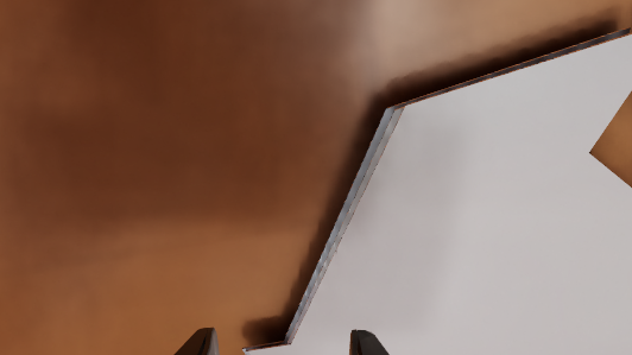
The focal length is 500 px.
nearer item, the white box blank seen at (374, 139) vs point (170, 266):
the white box blank seen at (374, 139)
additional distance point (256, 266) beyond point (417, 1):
0.033 metres
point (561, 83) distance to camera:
0.114 metres
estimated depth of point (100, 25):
0.112 metres
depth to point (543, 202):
0.129 metres
